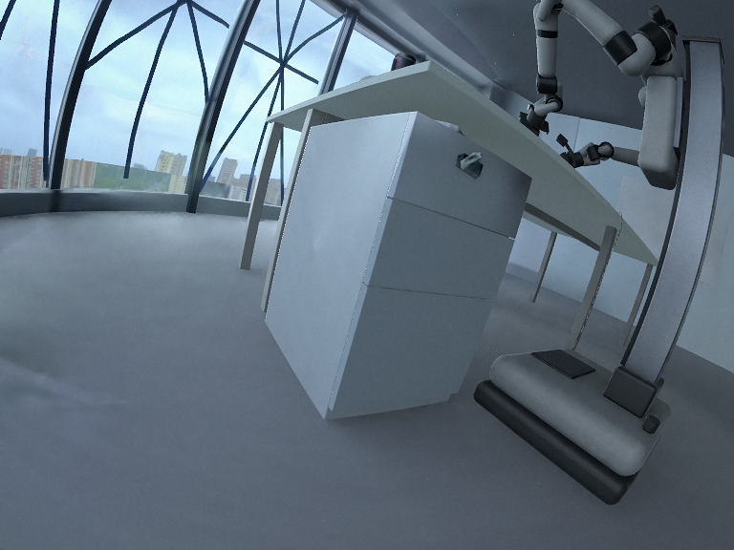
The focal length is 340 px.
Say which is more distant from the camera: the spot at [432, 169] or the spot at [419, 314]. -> The spot at [419, 314], it's more distant.
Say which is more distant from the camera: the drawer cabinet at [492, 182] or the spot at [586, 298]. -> The spot at [586, 298], it's more distant.
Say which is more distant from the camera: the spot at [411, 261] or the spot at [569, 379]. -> The spot at [569, 379], it's more distant.
